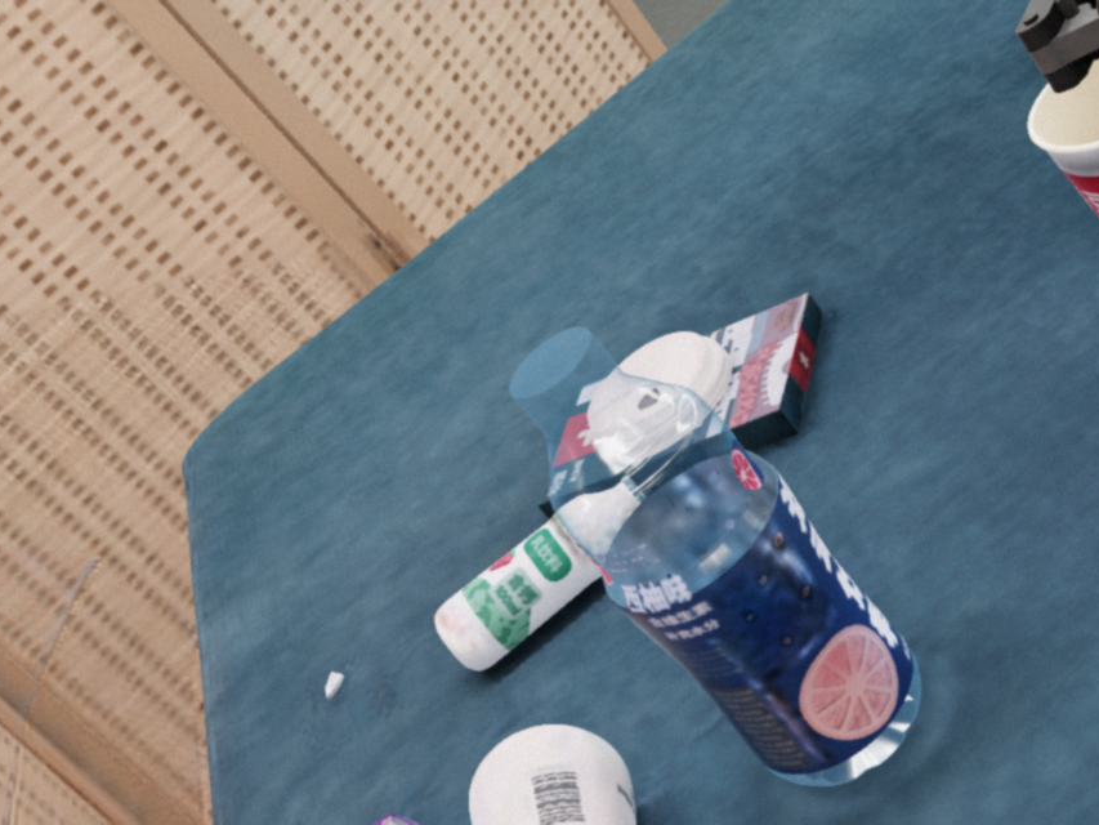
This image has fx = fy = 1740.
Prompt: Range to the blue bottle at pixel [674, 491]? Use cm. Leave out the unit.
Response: 57.0

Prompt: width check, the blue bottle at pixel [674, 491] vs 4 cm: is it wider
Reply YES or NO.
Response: YES

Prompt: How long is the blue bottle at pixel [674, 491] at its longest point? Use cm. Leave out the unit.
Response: 19.5

